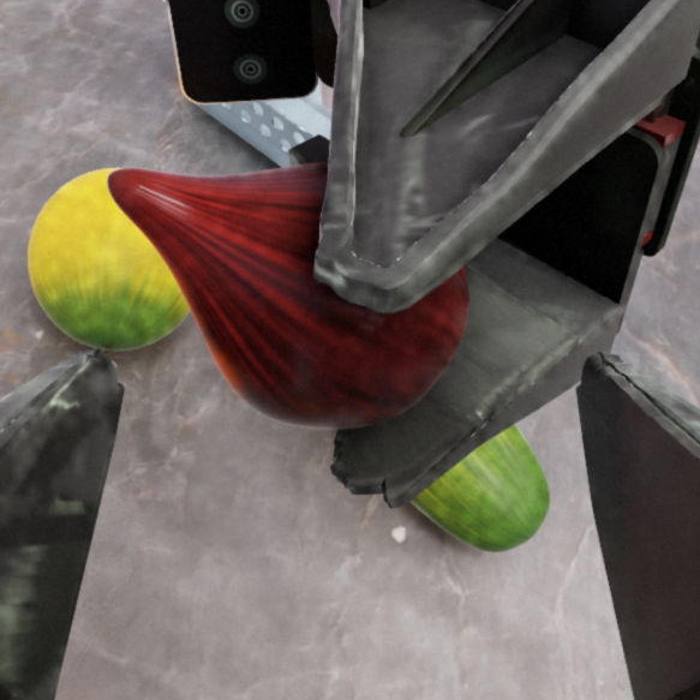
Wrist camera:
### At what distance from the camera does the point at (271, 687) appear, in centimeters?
31.4

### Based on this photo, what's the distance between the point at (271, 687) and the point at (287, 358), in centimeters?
22.2

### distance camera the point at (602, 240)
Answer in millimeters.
186

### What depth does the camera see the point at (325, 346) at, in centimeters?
12.8

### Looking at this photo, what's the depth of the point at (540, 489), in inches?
13.4

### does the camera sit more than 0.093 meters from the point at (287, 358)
Yes.

